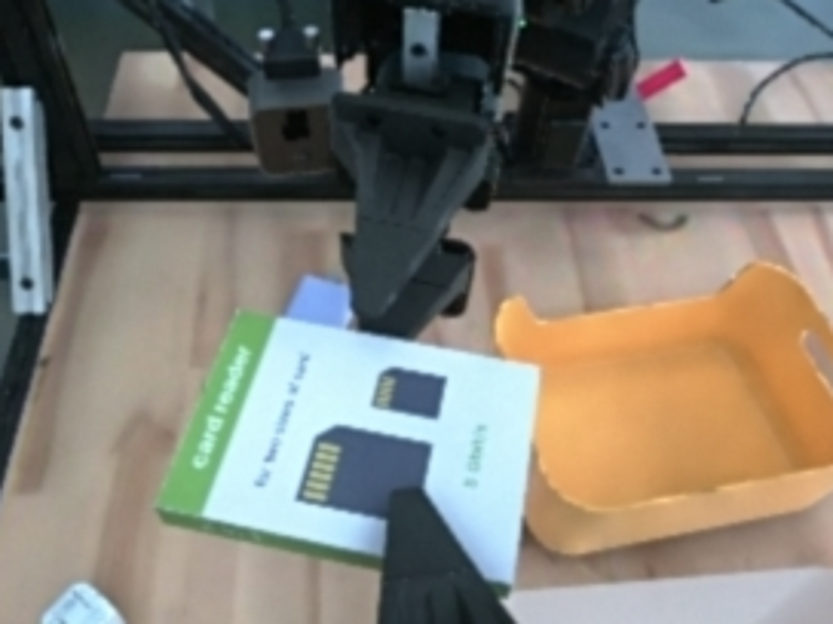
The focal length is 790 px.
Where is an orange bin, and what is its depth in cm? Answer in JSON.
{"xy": [702, 368], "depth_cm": 52.9}
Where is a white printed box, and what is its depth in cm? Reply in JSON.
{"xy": [304, 460], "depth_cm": 25.6}
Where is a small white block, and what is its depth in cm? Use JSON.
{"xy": [71, 613], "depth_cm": 38.8}
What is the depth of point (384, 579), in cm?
22.3
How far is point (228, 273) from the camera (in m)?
0.56
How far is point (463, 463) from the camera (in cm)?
25.7
